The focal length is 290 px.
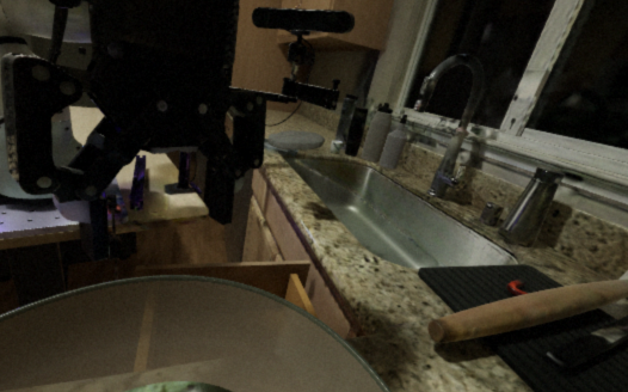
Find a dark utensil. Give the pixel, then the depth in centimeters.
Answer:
(561, 361), 36.2 centimeters

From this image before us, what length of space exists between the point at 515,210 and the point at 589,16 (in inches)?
21.68

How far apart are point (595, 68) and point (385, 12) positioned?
0.901 m

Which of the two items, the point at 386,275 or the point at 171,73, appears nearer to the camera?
the point at 171,73

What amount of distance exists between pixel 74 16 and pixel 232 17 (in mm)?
489

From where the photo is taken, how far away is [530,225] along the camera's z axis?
0.722m

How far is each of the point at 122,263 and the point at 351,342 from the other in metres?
1.765

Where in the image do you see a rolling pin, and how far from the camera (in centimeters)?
(559, 308), 42.9 centimeters

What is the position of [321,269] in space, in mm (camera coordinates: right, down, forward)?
(11, 146, 578)

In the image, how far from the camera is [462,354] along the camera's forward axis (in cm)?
36.9

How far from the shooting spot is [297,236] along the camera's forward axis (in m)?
0.696

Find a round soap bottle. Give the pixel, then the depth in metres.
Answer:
[386,159], 1.212 metres

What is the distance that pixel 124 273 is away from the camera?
5.159 feet

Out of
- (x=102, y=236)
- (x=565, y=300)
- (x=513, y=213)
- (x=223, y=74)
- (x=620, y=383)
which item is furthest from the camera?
(x=513, y=213)

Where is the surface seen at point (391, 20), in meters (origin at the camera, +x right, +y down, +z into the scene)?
(0.351, -0.823, 1.416)

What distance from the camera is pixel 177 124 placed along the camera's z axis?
169mm

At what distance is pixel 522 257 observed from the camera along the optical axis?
702 millimetres

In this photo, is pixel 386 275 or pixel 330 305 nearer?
pixel 386 275

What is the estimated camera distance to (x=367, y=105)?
156.2cm

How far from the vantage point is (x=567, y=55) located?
0.850 meters
